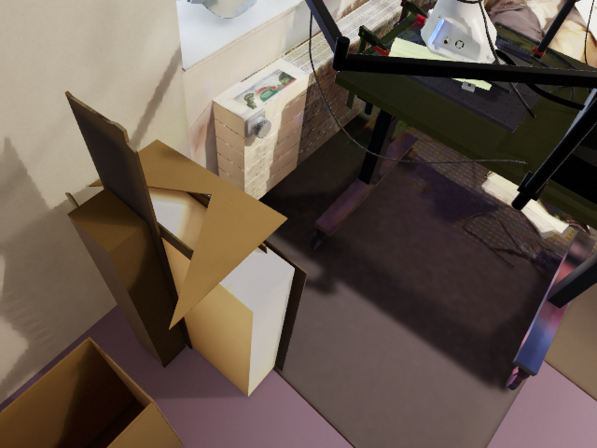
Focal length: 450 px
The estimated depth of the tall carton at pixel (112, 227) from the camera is 90.1 cm.
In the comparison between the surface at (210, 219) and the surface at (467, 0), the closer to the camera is the surface at (210, 219).
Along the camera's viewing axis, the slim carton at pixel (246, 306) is 89.3 cm out.
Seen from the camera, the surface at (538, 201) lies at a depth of 202.4 cm.
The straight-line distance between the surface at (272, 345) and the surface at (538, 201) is 144.1 cm.
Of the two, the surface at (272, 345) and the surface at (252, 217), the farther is the surface at (272, 345).
